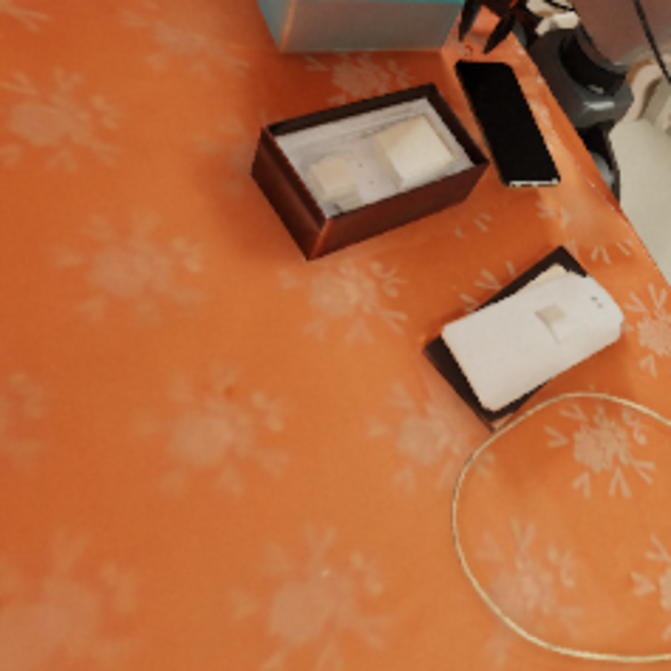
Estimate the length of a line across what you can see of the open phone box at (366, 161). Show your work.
Real size ≈ 11.1 cm
Edges: (345, 104), (393, 229)
Size in pixels = sqrt((393 - 345)^2 + (229 - 104)^2) = 134 px
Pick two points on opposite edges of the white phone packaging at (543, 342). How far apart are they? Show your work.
Real size ≈ 8.3 cm
Edges: (515, 294), (560, 372)
Size in pixels = sqrt((560 - 515)^2 + (372 - 294)^2) = 90 px
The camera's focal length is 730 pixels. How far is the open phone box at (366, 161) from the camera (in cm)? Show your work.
Distance from the camera = focal length * real size / size in pixels = 730 * 11.1 / 134 = 60.5 cm
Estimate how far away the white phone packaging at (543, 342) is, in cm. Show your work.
Distance from the camera = focal length * real size / size in pixels = 730 * 8.3 / 90 = 67.3 cm
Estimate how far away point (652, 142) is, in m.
1.404
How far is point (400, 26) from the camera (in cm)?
73.0
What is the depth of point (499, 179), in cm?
73.8
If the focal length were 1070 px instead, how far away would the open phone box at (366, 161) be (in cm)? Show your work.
Distance from the camera = focal length * real size / size in pixels = 1070 * 11.1 / 134 = 88.6 cm
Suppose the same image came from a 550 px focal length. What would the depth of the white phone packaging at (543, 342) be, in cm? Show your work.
Distance from the camera = focal length * real size / size in pixels = 550 * 8.3 / 90 = 50.7 cm
